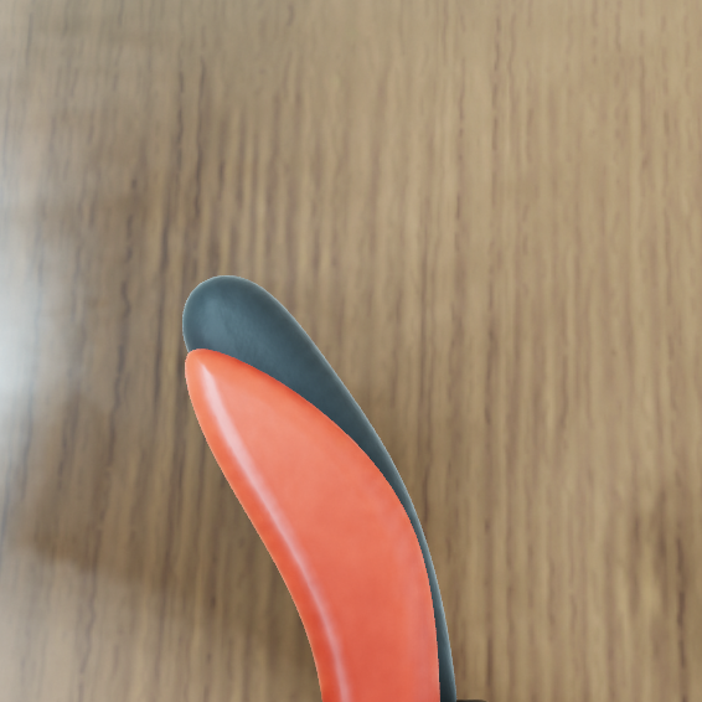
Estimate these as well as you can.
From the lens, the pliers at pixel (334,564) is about 84 mm away.
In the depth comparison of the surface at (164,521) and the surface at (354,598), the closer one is the surface at (354,598).
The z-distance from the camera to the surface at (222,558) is 173 mm.
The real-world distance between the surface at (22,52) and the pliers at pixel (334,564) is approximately 145 mm.
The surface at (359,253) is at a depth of 181 mm.
